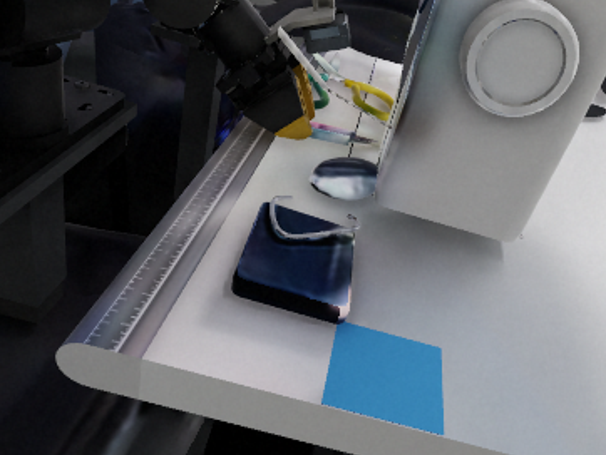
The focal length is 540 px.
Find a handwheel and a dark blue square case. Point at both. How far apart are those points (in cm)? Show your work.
Handwheel: at (536, 47), depth ≈ 35.1 cm
Dark blue square case: at (320, 278), depth ≈ 36.2 cm
Offset in the image plane ≈ 20.9 cm
Depth offset = 36.2 - 35.1 = 1.1 cm
Total distance = sqrt(offset in the image plane^2 + depth offset^2) = sqrt(20.9^2 + 1.1^2) = 20.9 cm
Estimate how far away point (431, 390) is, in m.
0.33
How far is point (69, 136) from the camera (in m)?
0.39
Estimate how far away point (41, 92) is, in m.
0.35
